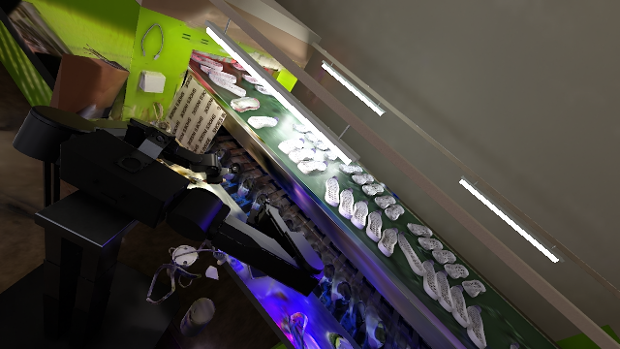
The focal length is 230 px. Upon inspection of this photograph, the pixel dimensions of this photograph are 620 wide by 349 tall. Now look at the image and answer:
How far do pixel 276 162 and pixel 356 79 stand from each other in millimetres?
1028

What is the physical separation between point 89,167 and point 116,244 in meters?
0.223

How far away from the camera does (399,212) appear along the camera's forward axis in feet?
4.725

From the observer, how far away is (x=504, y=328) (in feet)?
3.839

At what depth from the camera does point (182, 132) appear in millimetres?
1300

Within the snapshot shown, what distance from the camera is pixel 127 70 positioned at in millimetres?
1033

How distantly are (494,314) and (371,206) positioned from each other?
824 millimetres

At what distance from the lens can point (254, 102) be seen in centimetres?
141.4

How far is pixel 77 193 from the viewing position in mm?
592

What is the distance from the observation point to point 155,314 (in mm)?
1115

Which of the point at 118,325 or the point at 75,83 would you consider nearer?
the point at 75,83

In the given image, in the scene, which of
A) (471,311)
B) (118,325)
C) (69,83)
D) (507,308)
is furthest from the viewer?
(507,308)

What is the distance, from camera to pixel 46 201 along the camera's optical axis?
4.159 ft

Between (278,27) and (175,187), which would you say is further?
(278,27)

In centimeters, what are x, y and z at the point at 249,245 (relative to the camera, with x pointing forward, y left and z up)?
(64.8, 16.7, -19.7)

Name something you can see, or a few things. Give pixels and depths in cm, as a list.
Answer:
- brown carton [99, 81]: 97.3 cm
- white shoe sole [258, 120]: 126.2 cm

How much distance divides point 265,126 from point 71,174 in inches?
32.82

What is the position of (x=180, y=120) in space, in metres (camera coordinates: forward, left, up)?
(1.293, 0.713, 0.297)
